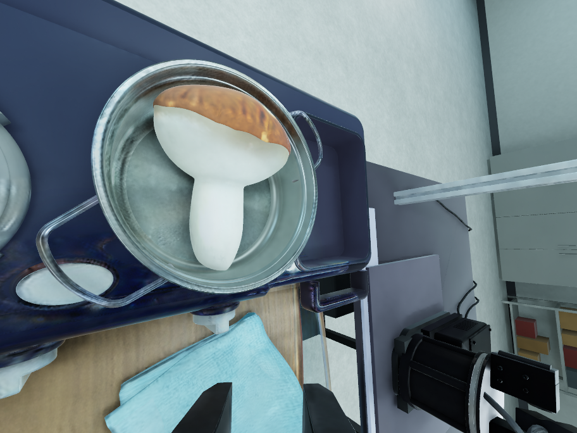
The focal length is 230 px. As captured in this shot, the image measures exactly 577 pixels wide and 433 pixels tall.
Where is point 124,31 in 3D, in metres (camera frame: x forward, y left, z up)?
(0.122, 0.086, 0.096)

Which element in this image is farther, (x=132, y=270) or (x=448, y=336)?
(x=448, y=336)

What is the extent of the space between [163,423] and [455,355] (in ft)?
1.039

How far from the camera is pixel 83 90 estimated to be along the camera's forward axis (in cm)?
10.7

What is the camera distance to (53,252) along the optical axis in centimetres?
9.5

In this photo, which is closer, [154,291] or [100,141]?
[100,141]

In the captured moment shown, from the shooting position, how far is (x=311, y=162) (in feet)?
0.442

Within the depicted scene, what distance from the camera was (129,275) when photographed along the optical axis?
11.1 centimetres

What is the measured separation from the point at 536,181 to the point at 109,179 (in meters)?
0.378

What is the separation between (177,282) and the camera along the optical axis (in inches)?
3.29

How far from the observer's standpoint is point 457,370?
270mm

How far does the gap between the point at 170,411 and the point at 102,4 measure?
236 millimetres

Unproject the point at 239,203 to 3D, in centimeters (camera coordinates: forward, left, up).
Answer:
(10.6, 2.2, 0.6)

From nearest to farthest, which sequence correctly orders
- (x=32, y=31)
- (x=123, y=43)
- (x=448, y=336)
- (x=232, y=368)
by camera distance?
(x=32, y=31) → (x=123, y=43) → (x=232, y=368) → (x=448, y=336)

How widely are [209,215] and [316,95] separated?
140.5 cm

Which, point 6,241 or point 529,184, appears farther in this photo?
point 529,184

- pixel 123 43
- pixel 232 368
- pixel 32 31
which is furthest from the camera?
pixel 232 368

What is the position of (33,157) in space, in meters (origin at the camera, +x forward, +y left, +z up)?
(0.095, 0.104, 0.024)

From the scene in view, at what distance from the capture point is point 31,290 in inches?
3.45

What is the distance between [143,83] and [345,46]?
1842 millimetres

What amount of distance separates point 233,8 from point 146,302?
4.346 feet

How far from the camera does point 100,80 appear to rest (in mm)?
111

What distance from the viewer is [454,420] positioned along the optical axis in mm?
259
